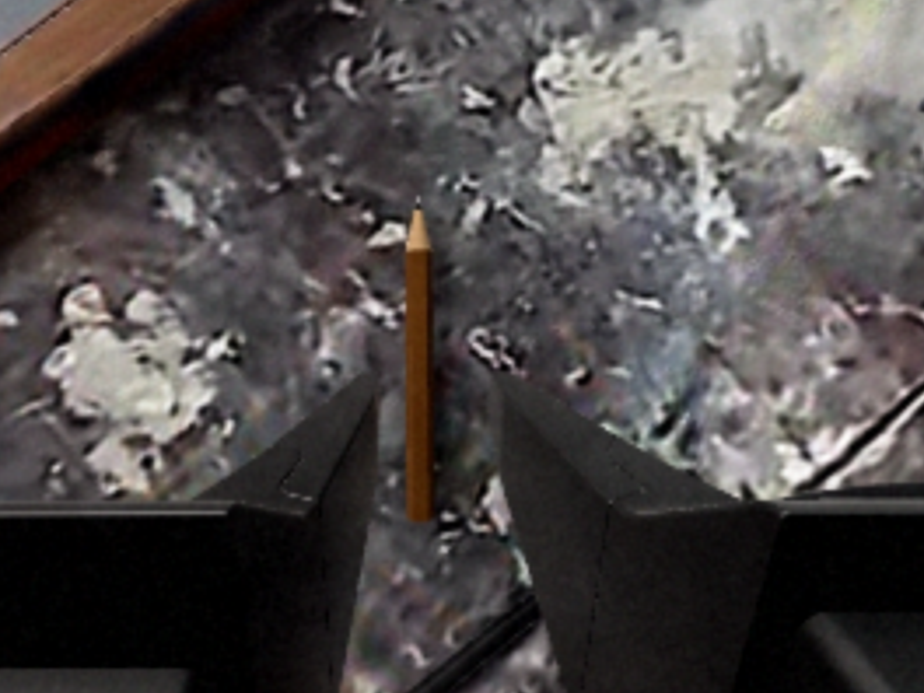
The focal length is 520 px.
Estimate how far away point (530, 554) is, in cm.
8.5
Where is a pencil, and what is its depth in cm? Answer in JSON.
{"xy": [418, 491], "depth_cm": 13.3}
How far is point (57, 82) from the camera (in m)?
0.13
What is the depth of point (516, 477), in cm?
9.0
